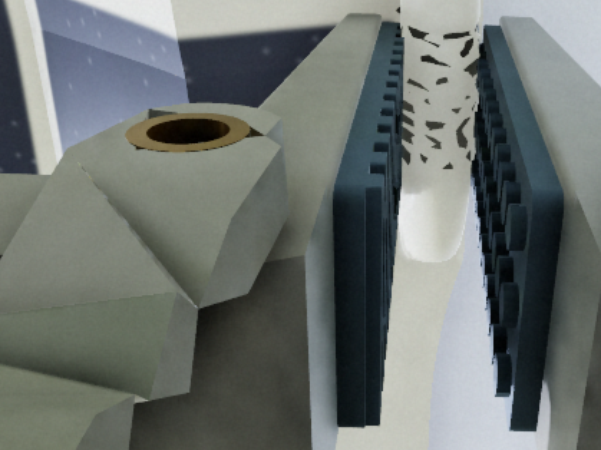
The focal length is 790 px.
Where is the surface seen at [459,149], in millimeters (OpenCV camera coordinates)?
(19, -9, 91)

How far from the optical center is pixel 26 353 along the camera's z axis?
2.5 cm

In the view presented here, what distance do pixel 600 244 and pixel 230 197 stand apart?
18 millimetres

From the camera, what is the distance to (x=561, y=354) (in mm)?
46

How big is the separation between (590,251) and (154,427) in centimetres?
2.5

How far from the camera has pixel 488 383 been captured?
0.145 m

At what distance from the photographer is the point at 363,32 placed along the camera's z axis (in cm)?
8.7

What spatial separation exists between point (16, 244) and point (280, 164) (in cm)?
1.2

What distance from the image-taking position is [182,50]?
0.097 m

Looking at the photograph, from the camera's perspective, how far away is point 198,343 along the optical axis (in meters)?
0.040

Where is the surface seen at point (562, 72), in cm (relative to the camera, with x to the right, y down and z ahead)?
(2.4, -1.4, 7.1)

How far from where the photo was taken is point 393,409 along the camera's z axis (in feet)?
0.440

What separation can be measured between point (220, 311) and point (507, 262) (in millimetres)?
26

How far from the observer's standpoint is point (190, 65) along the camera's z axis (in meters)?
0.098

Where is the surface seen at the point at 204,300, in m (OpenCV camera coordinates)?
(-0.003, 0.003, 0.029)

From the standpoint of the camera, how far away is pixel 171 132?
0.042 meters
